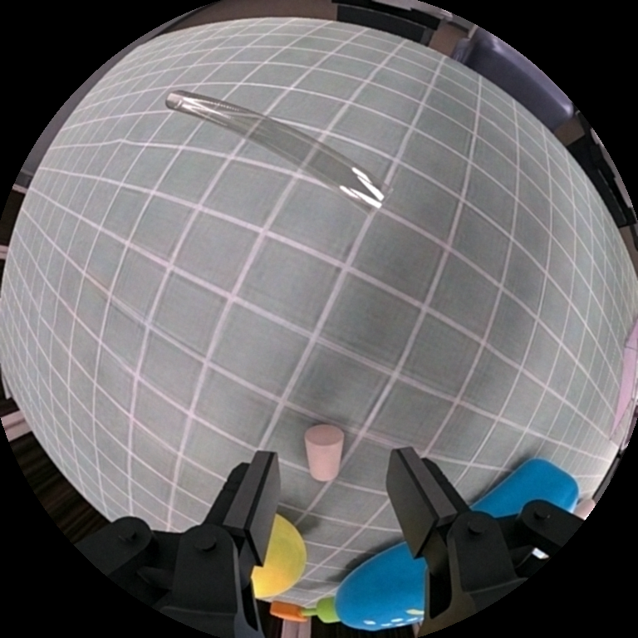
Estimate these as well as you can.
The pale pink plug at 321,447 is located 0.029 m from the end effector's fingertips.
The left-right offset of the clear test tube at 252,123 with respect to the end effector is 0.042 m left.
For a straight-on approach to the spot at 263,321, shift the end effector 0.034 m left and 0.053 m up.
